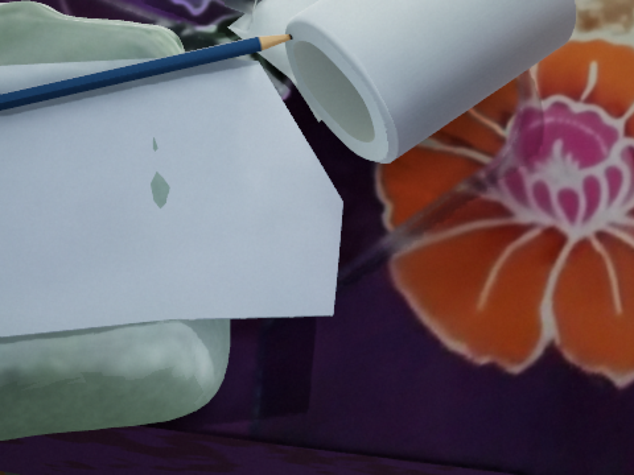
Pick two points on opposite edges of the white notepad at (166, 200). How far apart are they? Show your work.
True size ≈ 10.7 cm
Edges: (158, 75), (175, 319)
Size in the image = √((175 − 158)² + (319 − 75)²) = 245 px
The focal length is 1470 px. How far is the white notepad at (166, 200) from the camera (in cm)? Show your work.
Depth = focal length × true size ÷ size in the image = 1470 × 10.7 ÷ 245 = 64.2 cm
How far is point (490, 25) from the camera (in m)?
0.629
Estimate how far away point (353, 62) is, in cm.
60.7
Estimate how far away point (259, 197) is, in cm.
61.9
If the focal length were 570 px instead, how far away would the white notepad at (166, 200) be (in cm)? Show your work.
Depth = focal length × true size ÷ size in the image = 570 × 10.7 ÷ 245 = 24.9 cm
